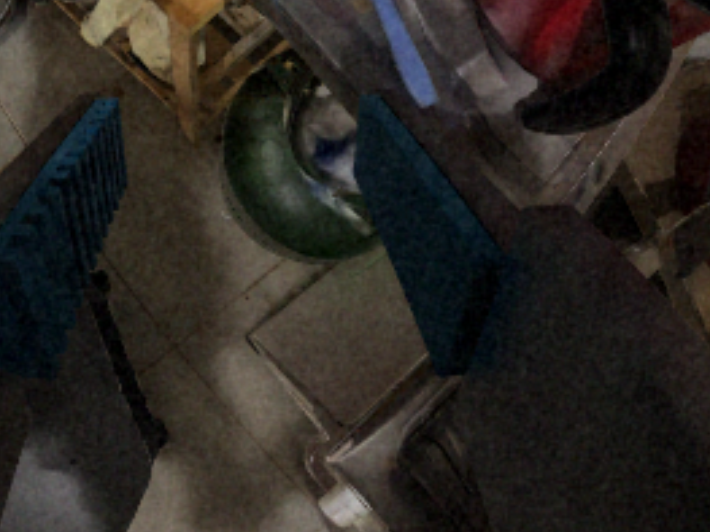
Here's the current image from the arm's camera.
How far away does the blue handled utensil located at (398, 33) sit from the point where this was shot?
0.270 metres
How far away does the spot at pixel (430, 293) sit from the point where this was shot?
0.056 metres
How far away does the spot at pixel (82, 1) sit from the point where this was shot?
0.714 metres
